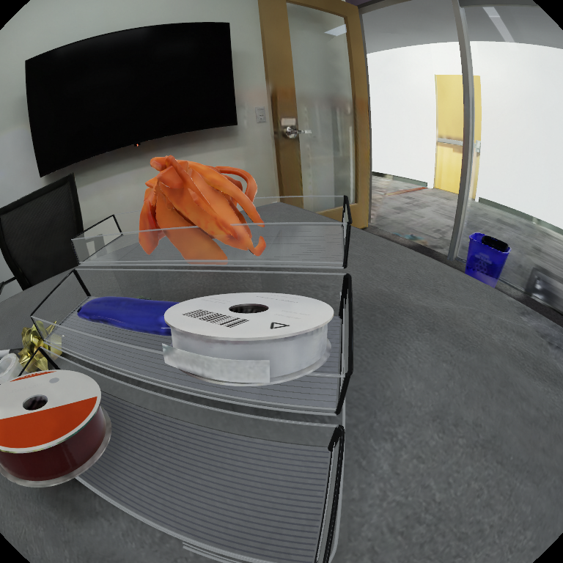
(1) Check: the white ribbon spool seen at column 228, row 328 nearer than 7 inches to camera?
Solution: Yes
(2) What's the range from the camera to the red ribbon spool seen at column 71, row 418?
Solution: 3.8 inches
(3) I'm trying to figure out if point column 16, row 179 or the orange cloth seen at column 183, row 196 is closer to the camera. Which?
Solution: The orange cloth seen at column 183, row 196
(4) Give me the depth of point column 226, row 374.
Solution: 3.5 inches
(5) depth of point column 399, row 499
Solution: 3.6 inches
